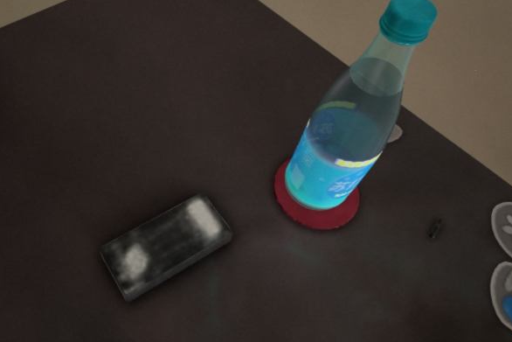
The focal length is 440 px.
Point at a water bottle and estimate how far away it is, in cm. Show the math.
Position in the image: (332, 142)
Endpoints: (318, 104), (388, 139)
Apparent size = √((388 - 318)² + (139 - 104)²) = 78 px
True size ≈ 6.2 cm
Distance = focal length · true size / apparent size = 440 · 6.2 / 78 = 35.0 cm
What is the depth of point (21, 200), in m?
0.448
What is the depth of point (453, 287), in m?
0.418
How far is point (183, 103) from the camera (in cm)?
53.1
